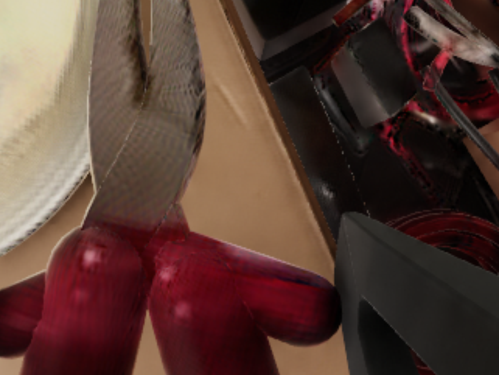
Taken left-right from the claw, the small dark grey adapter at (370, 86) is located seventy-one millimetres right.
The axial distance from the jaws to the small dark grey adapter at (370, 86) is one hundred twenty-three millimetres.
